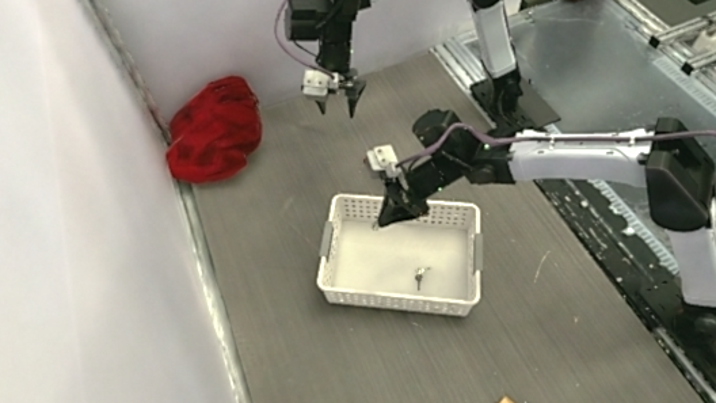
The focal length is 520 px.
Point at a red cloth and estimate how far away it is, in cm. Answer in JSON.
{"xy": [202, 156], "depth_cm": 115.9}
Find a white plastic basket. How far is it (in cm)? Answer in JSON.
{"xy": [391, 276], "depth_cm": 102.5}
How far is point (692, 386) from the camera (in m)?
0.898
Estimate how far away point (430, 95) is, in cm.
129.8
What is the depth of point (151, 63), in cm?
112.4
